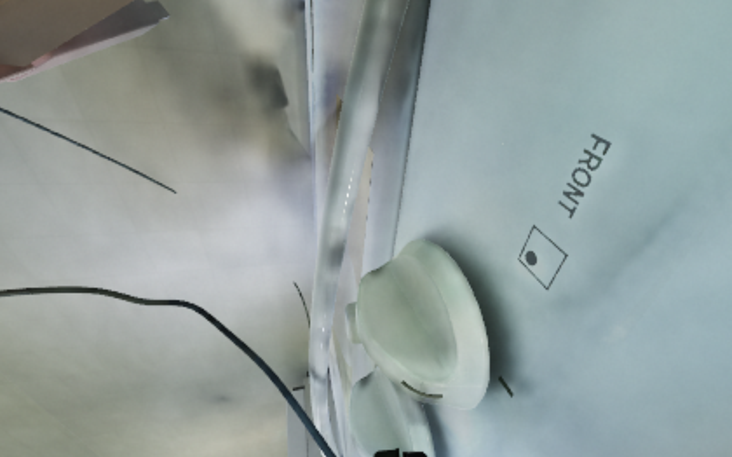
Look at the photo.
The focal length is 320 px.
### Find the distance between the stove knob at (424, 299) and point (490, 396). Use a full sentence.
From the stove knob at (424, 299) to point (490, 396) it is 3.6 centimeters.

### In terms of distance to the camera, which is greater: the stove knob at (424, 299) or point (239, 184)? Use a full sentence.
Between the stove knob at (424, 299) and point (239, 184), the one lying at greater depth is point (239, 184).

### At what distance from the camera does point (490, 396) appear? Use a full sentence.
Point (490, 396) has a depth from the camera of 9.0 centimeters.

### How much more remote from the camera is point (44, 246) than point (473, 416)? Use a full sentence.
The camera's distance to point (44, 246) is greater than its distance to point (473, 416) by 87.5 centimeters.

### So how much further back is point (311, 250) than point (699, 422), then? Use a full sentence.
Point (311, 250) is farther from the camera than point (699, 422) by 109.1 centimeters.

